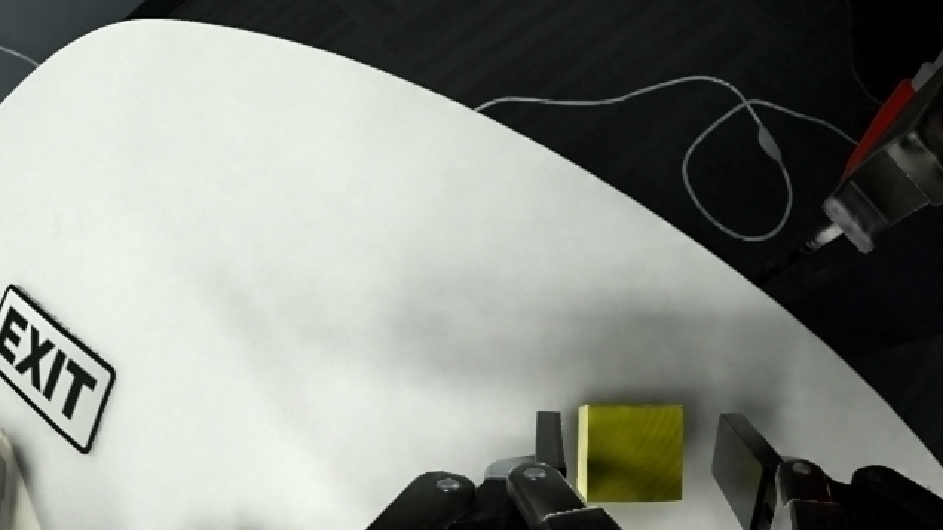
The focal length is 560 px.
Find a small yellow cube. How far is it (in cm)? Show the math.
Position in the image: (651, 455)
Endpoints: (630, 405), (630, 501)
Size in the image = 501 - 405 = 96 px
Physical size ~ 2.9 cm
Depth = focal length * physical size / size in the image = 560 * 2.9 / 96 = 16.9 cm
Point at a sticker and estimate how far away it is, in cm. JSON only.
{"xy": [18, 343], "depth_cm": 18.0}
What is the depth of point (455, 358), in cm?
19.4
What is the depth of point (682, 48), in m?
1.03
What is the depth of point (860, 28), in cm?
24.9
